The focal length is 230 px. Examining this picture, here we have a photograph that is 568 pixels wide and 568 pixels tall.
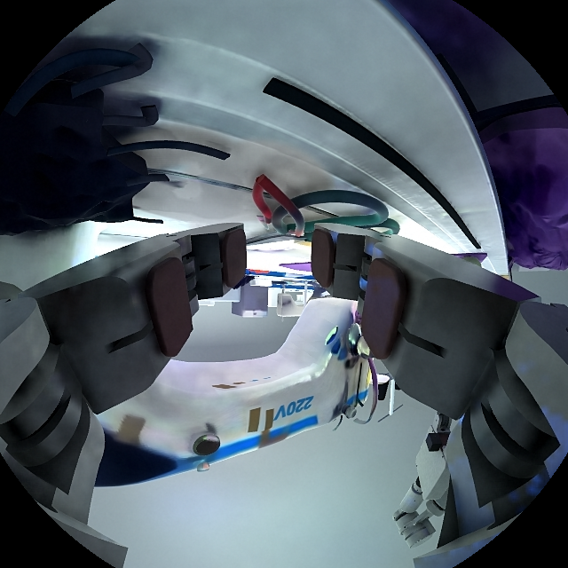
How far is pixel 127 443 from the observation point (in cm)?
10.0

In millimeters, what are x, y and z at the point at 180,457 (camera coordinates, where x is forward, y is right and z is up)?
(126, -79, -132)

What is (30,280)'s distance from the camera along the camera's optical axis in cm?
7.5

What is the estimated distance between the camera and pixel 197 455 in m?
0.135

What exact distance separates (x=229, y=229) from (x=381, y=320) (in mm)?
87

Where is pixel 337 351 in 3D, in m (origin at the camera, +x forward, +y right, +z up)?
(0.238, 0.059, -0.075)

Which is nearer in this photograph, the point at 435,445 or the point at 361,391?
the point at 361,391

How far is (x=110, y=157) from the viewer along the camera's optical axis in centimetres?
6.1

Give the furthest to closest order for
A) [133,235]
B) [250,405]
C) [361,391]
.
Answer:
1. [361,391]
2. [133,235]
3. [250,405]

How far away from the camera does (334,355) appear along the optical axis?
235mm

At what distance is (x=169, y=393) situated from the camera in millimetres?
134

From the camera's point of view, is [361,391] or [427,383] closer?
[427,383]

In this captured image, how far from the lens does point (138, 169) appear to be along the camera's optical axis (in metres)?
0.077

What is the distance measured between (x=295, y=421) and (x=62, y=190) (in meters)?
0.249

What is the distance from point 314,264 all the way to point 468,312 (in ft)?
0.324

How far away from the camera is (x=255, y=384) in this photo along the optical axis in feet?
0.610

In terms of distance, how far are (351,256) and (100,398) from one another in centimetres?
11.1
